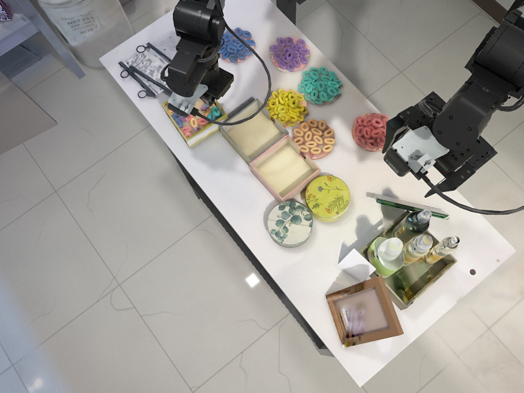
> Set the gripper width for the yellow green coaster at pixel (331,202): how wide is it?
101 millimetres
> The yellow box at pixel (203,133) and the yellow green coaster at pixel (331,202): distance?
344 millimetres
